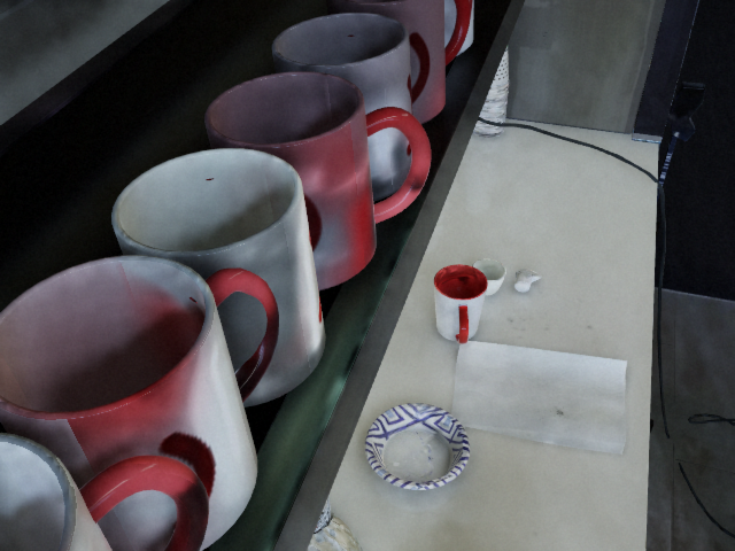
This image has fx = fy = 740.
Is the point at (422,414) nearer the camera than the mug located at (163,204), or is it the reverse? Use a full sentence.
In the depth comparison of the point at (422,414) and the mug located at (163,204), the closer one is the mug located at (163,204).
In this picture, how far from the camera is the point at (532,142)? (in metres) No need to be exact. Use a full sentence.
The distance from the camera to the point at (532,142) comes out to 1.78 m.
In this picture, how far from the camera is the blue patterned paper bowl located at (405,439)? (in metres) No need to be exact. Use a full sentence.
Seen from the camera, the blue patterned paper bowl located at (405,439) lies at a depth of 1.13 m.
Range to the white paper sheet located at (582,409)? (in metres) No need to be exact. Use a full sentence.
The image puts the white paper sheet located at (582,409) at a depth of 1.16 m.
